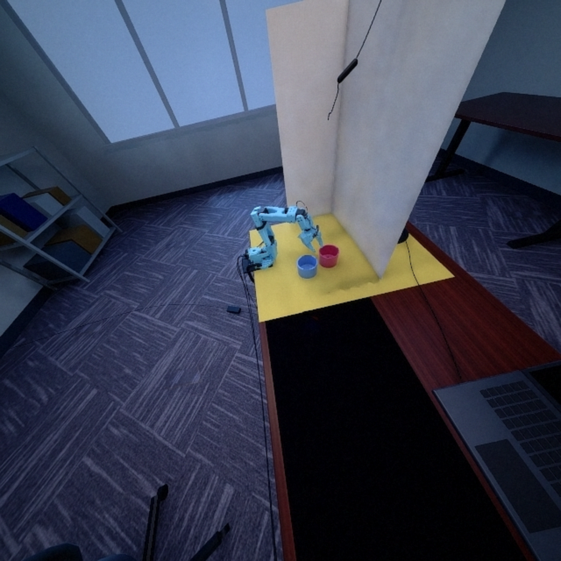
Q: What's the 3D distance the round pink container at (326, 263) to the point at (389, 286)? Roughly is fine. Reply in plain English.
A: A string stretched from the round pink container at (326, 263) to the point at (389, 286) would measure 0.24 m.
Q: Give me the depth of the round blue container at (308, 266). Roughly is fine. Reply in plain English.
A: From where the picture was taken, the round blue container at (308, 266) is about 0.75 m away.
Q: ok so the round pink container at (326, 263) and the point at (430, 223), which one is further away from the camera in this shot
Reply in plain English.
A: In this photo, of the round pink container at (326, 263) and the point at (430, 223), the more distant one is the point at (430, 223).
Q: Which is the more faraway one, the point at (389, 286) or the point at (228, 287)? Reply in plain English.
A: Between the point at (389, 286) and the point at (228, 287), the object deeper in the scene is the point at (228, 287).
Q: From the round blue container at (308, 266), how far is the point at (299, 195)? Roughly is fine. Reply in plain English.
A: The round blue container at (308, 266) and the point at (299, 195) sit about 0.37 m from each other.
